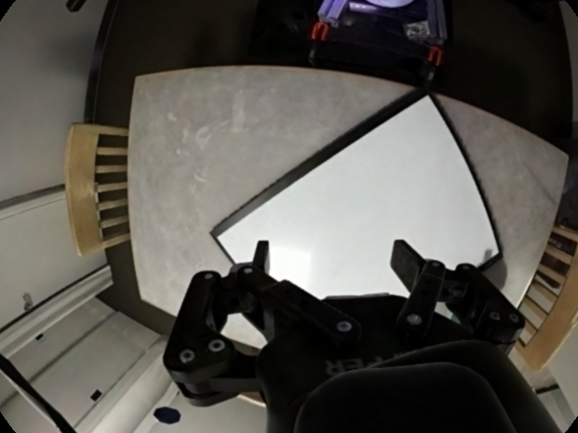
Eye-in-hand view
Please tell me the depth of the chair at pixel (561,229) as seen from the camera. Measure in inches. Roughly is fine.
14 in

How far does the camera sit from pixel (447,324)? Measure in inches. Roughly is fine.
3 in

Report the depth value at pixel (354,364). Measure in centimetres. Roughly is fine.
6 cm

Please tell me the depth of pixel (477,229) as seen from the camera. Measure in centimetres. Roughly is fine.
41 cm

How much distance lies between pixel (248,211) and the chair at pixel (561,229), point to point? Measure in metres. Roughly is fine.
0.87 m

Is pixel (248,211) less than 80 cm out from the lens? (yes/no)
Yes

